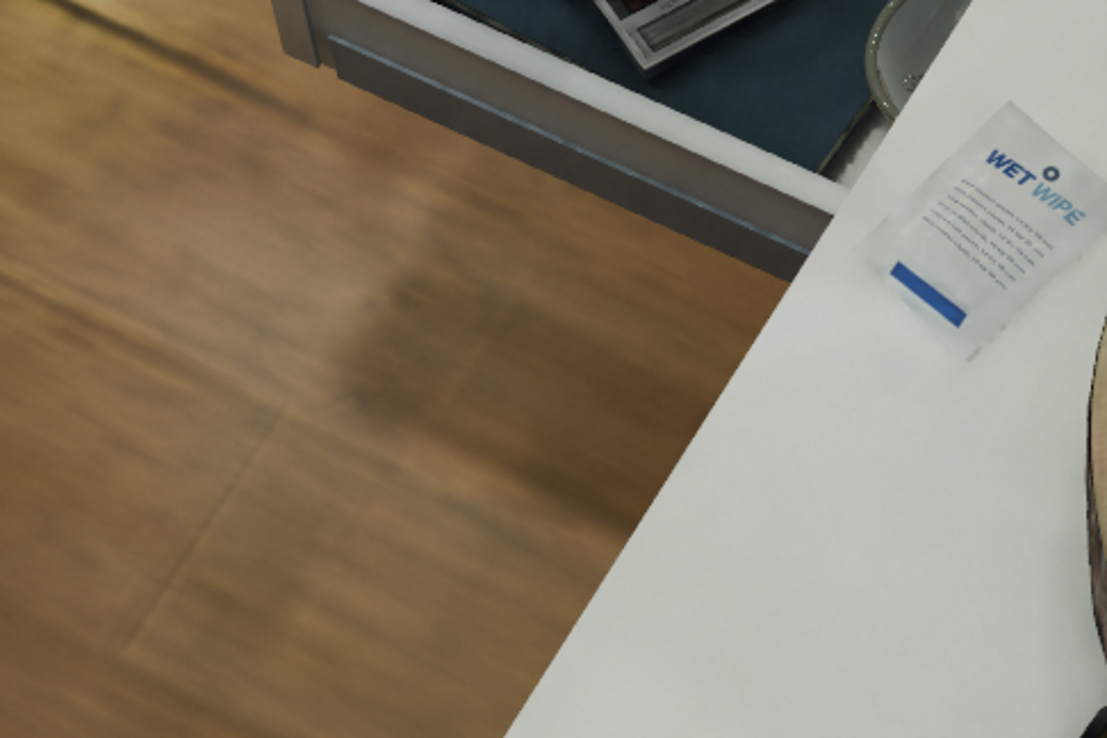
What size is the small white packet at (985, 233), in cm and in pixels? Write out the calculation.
Real size ≈ 8.0 cm
Opposite edges: (909, 306), (1070, 152)
Apparent size = √((1070 − 909)² + (306 − 152)²) = 223 px
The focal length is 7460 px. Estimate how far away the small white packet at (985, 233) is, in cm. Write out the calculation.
Distance = focal length × real size ÷ apparent size = 7460 × 8.0 ÷ 223 = 267.6 cm
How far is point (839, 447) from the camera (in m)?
2.51
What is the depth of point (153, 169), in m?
3.45
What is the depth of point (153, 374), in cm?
339.5
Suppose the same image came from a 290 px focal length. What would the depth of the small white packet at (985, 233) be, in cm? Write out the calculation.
Distance = focal length × real size ÷ apparent size = 290 × 8.0 ÷ 223 = 10.4 cm
